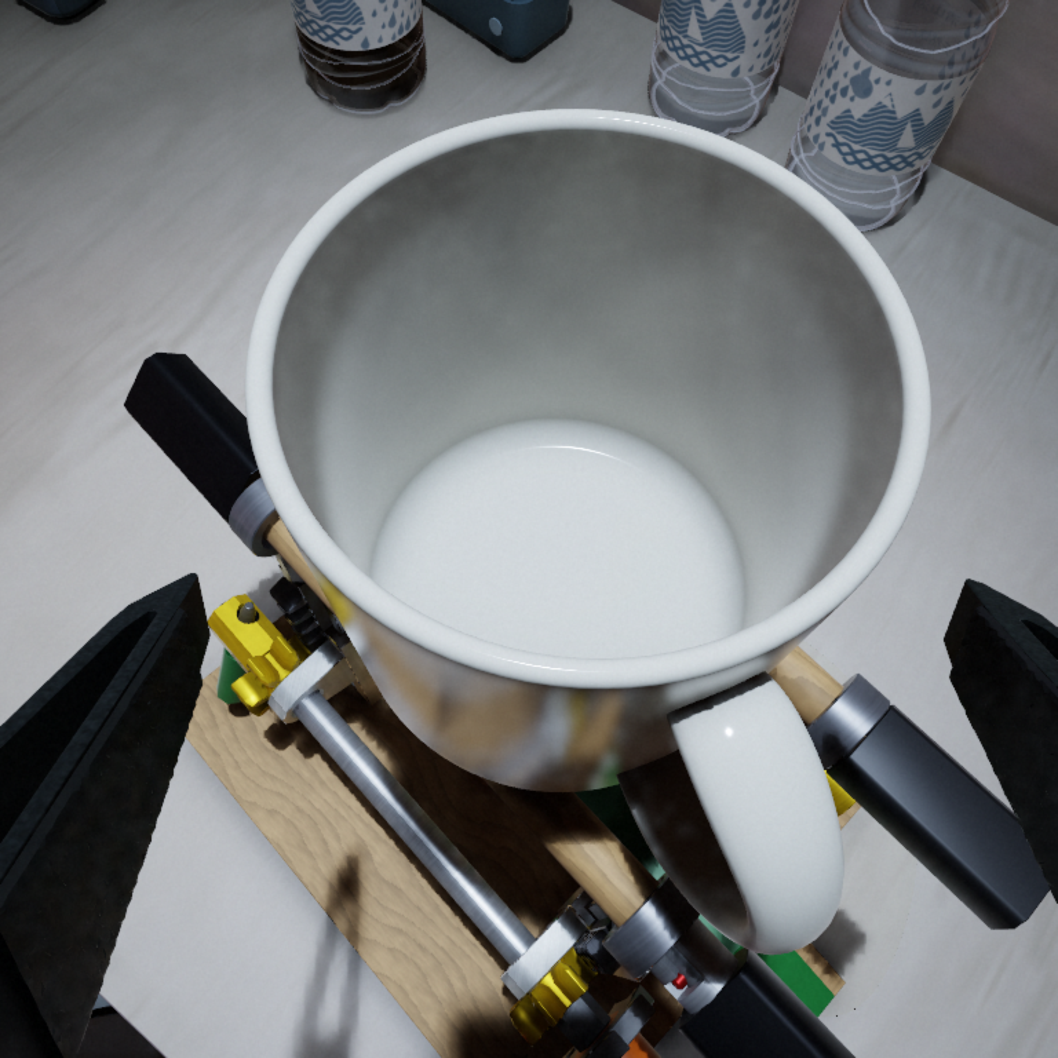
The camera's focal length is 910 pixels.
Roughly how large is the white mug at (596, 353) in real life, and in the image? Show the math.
Physical size ≈ 11.0 cm
Opposite edges: (512, 786), (643, 114)
Size in the image = √((643 - 512)² + (786 - 114)²) = 685 px
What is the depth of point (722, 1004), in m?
0.170
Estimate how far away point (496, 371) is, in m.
0.190
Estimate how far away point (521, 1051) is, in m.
0.294
